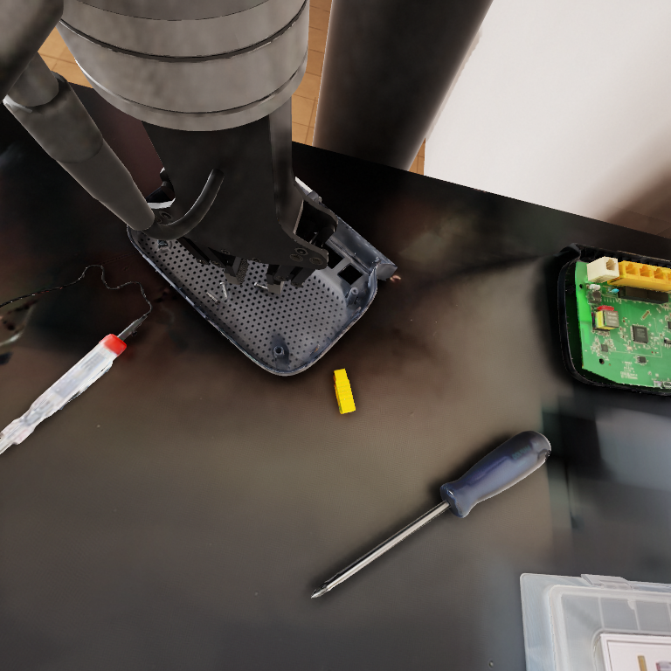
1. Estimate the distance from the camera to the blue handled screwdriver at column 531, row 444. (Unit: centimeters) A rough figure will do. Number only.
23
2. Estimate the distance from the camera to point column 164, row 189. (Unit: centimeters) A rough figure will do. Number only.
16
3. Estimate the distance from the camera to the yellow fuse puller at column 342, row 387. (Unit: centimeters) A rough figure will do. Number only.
24
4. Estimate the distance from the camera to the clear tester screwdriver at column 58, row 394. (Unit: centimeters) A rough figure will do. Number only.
20
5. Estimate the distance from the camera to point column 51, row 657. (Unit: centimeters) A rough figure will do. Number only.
17
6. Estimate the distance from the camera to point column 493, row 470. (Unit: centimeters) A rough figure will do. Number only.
22
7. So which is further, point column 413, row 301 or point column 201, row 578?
point column 413, row 301
